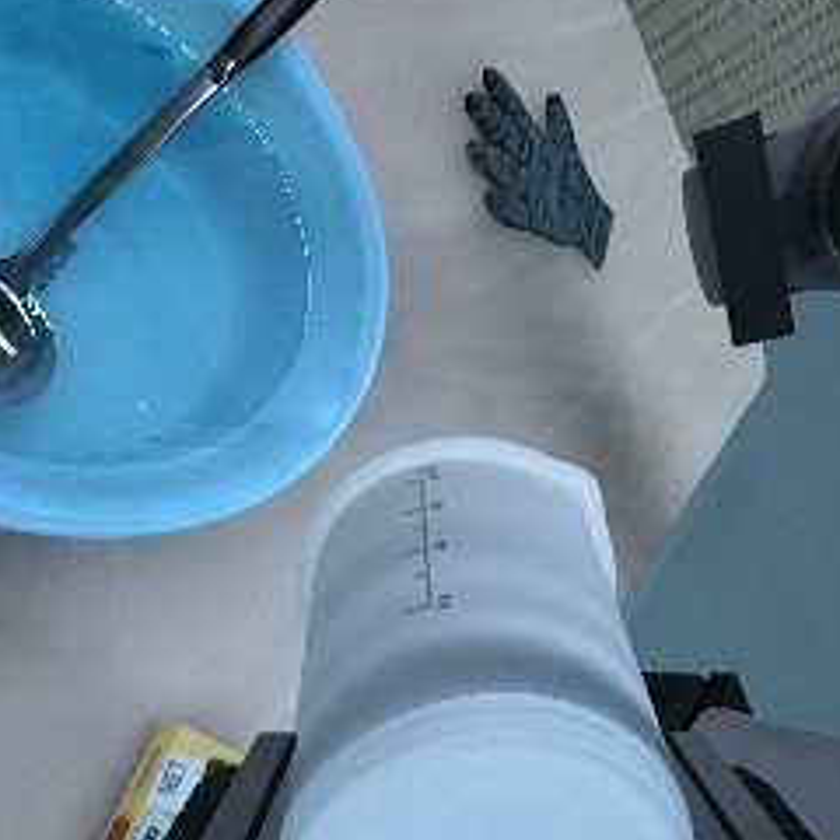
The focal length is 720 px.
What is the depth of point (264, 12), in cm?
31.2
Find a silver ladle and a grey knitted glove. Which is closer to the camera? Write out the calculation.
Silver ladle: pixel (162, 120), depth: about 30.2 cm
Grey knitted glove: pixel (558, 215), depth: about 58.6 cm
Comparison: 30.2 < 58.6
Closer: silver ladle
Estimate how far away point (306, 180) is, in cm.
34.7
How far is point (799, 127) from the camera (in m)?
0.300
